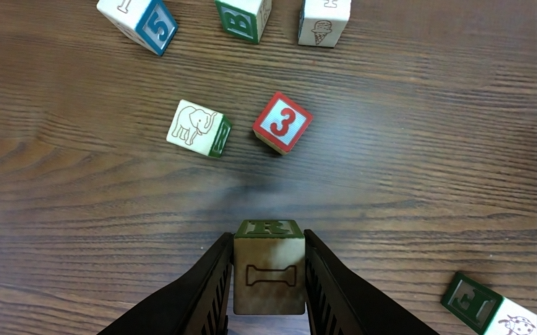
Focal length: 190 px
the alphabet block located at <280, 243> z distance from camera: 7.4 centimetres.
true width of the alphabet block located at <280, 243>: 2.8 centimetres.
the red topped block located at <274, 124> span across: 2.9 centimetres.
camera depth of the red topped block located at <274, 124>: 12.1 centimetres.
